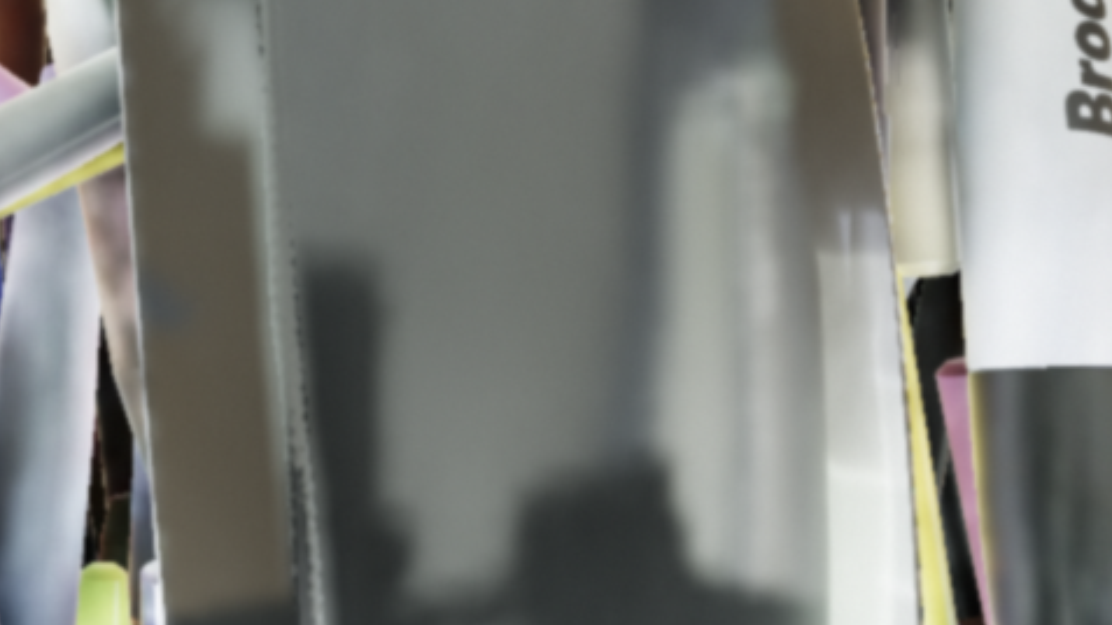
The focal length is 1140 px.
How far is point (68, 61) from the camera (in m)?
0.115
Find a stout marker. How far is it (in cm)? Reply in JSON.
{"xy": [1071, 276], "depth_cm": 12.0}
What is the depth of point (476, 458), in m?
0.083
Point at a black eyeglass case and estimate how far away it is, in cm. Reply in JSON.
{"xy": [686, 497], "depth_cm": 8.9}
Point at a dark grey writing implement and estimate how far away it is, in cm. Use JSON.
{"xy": [57, 129], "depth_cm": 10.5}
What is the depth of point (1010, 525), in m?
0.121
